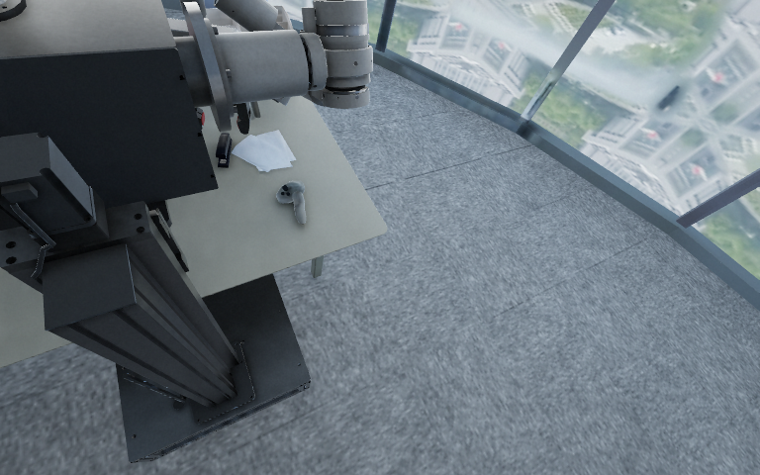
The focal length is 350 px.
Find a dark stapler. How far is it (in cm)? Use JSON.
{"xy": [224, 150], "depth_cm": 104.4}
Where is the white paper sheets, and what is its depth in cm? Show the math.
Pixel: (274, 155)
Edge pixels: (239, 157), (288, 147)
Size in pixels = sqrt((288 - 239)^2 + (157 - 147)^2) = 50 px
Actual size ≈ 16.1 cm
Depth = focal length * actual size / size in pixels = 350 * 16.1 / 50 = 112.7 cm
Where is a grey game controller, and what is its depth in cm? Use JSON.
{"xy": [290, 194], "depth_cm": 104.6}
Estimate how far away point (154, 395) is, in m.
1.020
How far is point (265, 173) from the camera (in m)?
1.099
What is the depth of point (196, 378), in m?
0.716
